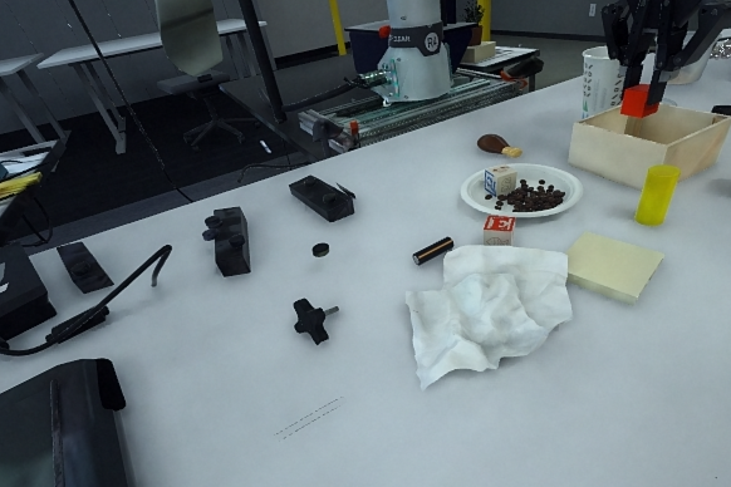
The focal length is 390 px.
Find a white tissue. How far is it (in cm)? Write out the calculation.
Location: (462, 308)
Edge pixels: (413, 341), (525, 307)
Size in the image = √((525 − 413)² + (341 − 307)²) = 117 px
True size ≈ 10.1 cm
Distance = focal length × true size ÷ size in the image = 390 × 10.1 ÷ 117 = 33.7 cm
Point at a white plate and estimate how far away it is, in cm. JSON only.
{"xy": [553, 177], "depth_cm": 52.8}
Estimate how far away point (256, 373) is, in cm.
33.7
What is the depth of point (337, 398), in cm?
30.7
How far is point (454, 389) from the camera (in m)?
0.300
